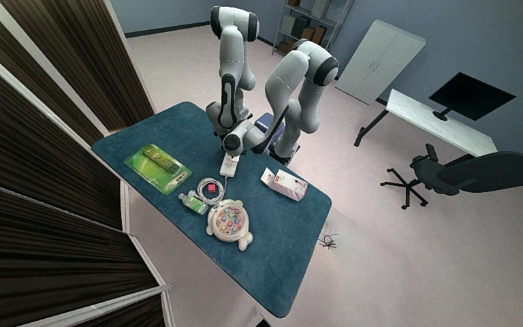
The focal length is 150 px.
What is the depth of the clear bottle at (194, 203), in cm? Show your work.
True span ≈ 15.2 cm
Edge pixels: (181, 196), (206, 210)
Apparent span = sqrt((206 - 181)^2 + (210 - 196)^2) = 29 px
Distance from the camera = focal length * true span / apparent span = 150 * 15.2 / 29 = 78.6 cm
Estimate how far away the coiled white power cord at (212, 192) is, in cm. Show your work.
True span ≈ 15.9 cm
Edge pixels: (198, 185), (222, 198)
Apparent span = sqrt((222 - 198)^2 + (198 - 185)^2) = 27 px
Distance from the camera = focal length * true span / apparent span = 150 * 15.9 / 27 = 88.3 cm
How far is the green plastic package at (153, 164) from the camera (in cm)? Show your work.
True span ≈ 34.5 cm
Edge pixels: (136, 150), (180, 185)
Apparent span = sqrt((180 - 136)^2 + (185 - 150)^2) = 56 px
Distance from the camera = focal length * true span / apparent span = 150 * 34.5 / 56 = 92.4 cm
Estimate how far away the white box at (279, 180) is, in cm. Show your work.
True span ≈ 28.7 cm
Edge pixels: (263, 173), (304, 193)
Apparent span = sqrt((304 - 263)^2 + (193 - 173)^2) = 46 px
Distance from the camera = focal length * true span / apparent span = 150 * 28.7 / 46 = 93.6 cm
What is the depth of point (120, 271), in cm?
78.2
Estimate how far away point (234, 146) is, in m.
0.64
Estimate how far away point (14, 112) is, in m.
0.66
